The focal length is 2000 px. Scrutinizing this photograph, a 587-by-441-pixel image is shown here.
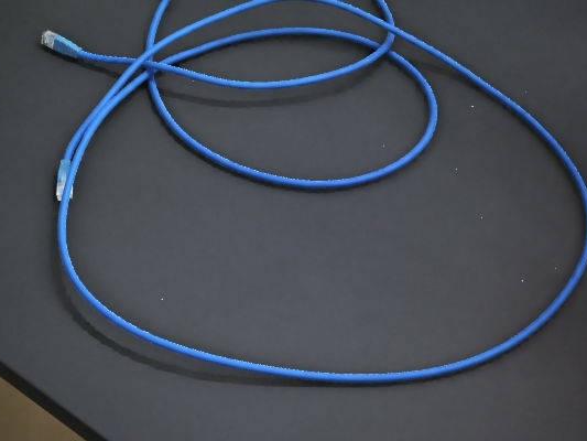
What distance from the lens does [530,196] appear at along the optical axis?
1.639 meters

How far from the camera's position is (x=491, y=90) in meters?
1.730

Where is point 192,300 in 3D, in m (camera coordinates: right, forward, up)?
(-0.078, 1.538, -0.061)

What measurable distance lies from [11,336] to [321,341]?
23.3 cm

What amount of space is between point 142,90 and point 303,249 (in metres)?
0.239

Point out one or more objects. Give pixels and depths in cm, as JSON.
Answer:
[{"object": "blue network cable", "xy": [51, 40], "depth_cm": 175.6}]

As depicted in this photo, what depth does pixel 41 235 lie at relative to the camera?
5.205 ft

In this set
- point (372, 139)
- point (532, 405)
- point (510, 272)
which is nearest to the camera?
point (532, 405)

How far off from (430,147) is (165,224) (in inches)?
9.47

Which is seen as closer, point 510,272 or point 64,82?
point 510,272

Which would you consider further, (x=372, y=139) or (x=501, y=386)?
(x=372, y=139)

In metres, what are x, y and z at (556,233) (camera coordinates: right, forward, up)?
(0.211, 1.607, -0.010)

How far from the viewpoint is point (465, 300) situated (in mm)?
1547

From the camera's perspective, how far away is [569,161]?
1.662 meters

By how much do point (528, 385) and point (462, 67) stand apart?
0.367 meters

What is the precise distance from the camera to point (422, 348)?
1507mm

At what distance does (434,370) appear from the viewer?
1481 mm

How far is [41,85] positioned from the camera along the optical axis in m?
1.727
